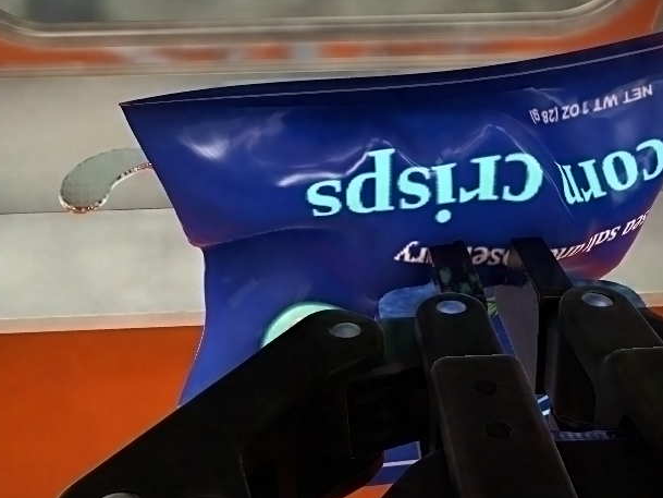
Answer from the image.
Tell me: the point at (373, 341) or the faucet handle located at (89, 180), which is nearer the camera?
the point at (373, 341)
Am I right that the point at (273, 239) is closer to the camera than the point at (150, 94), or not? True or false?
true
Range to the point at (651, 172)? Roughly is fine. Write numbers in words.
seven inches
